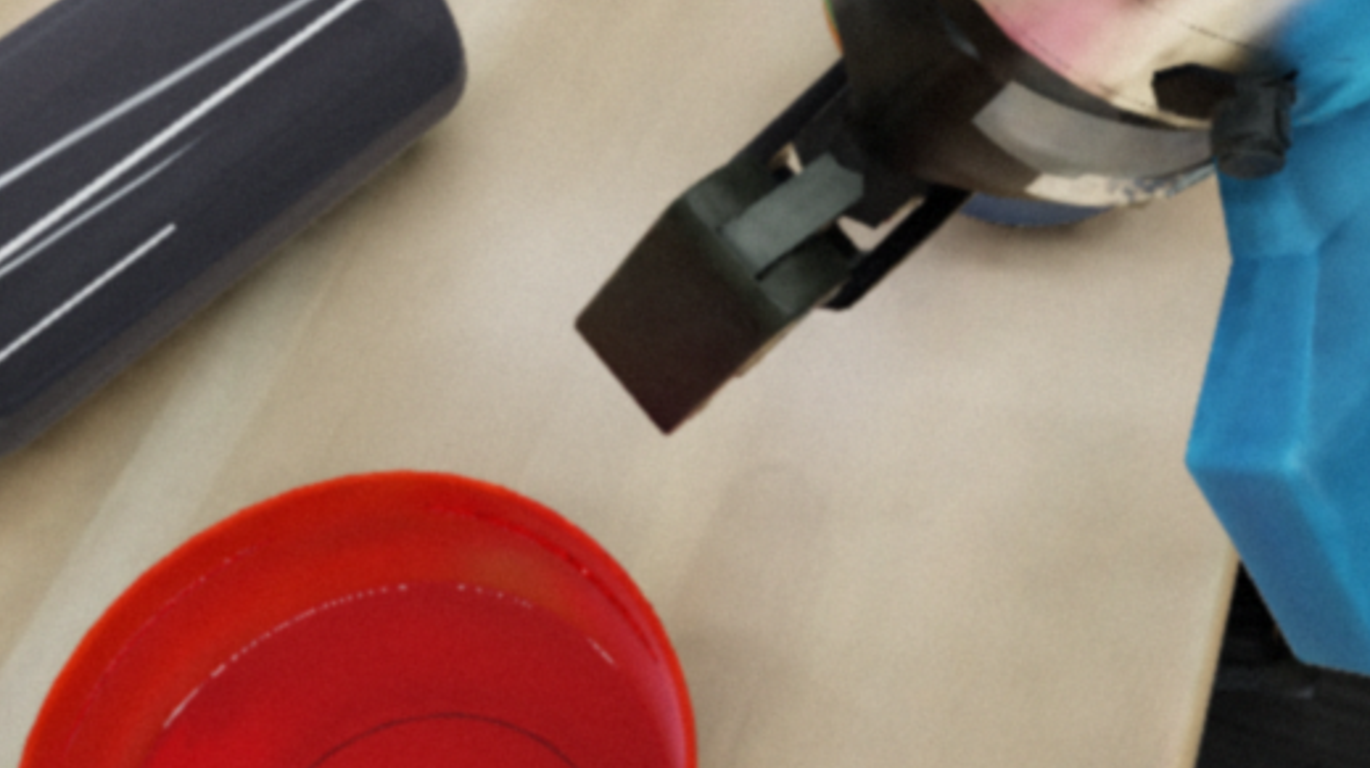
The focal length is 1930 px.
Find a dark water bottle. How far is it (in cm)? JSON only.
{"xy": [154, 154], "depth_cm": 49.4}
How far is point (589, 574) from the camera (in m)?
0.419
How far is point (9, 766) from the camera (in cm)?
47.4
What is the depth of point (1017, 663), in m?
0.477
